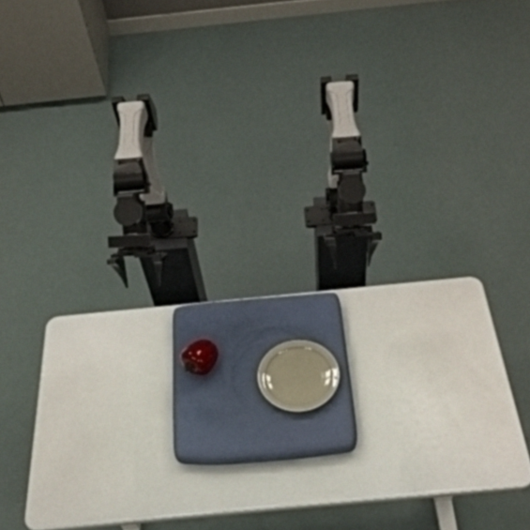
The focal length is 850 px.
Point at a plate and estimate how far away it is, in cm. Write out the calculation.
Position in the image: (295, 371)
Opposite edges: (257, 376), (339, 376)
Apparent size = 339 - 257 = 82 px
Actual size: about 19.5 cm
Depth = focal length * actual size / apparent size = 850 * 19.5 / 82 = 202.1 cm
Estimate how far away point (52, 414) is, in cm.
208.7
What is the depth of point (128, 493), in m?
1.963
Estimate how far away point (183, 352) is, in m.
2.030
